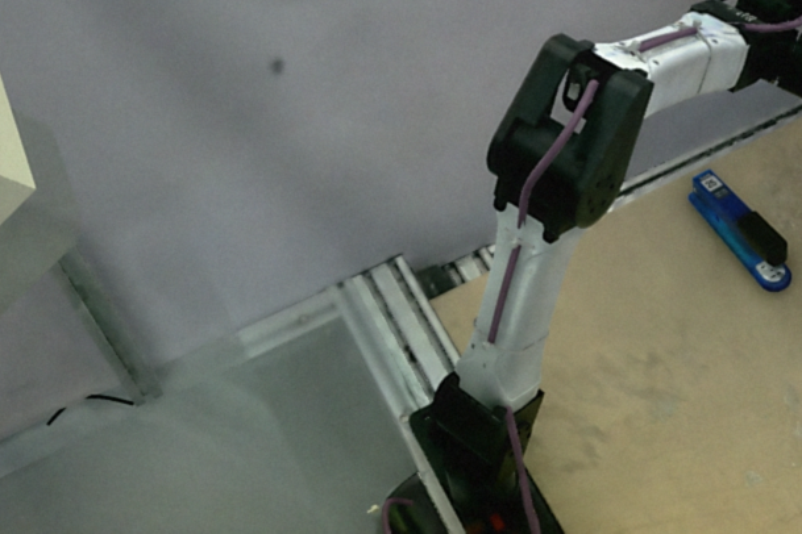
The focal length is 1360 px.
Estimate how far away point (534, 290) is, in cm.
109.2
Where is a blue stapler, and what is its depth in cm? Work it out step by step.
Position in the image: (760, 259)
Opposite edges: (698, 175), (790, 283)
Apparent size = sqrt((790 - 698)^2 + (283 - 175)^2) = 142 px
Physical size ≈ 15.2 cm
Depth = focal length * physical size / apparent size = 1360 * 15.2 / 142 = 145.6 cm
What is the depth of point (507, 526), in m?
1.244
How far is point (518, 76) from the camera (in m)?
1.358
